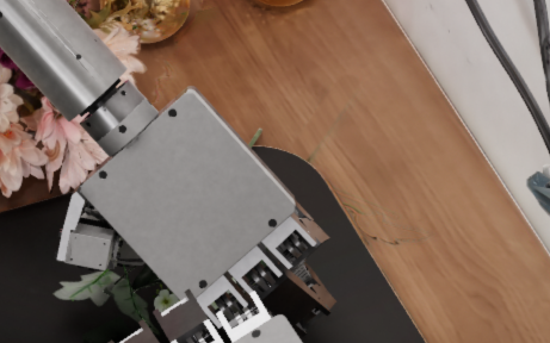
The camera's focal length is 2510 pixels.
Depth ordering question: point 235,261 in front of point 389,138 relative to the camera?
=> yes
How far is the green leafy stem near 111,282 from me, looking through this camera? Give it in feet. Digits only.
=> 5.7
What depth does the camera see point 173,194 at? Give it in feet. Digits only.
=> 5.2
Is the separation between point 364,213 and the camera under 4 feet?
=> no
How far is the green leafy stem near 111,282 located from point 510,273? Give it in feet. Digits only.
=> 1.0
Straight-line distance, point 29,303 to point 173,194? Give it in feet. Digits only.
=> 0.8
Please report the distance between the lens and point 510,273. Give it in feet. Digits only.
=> 6.0
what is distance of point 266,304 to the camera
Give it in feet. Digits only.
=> 5.2
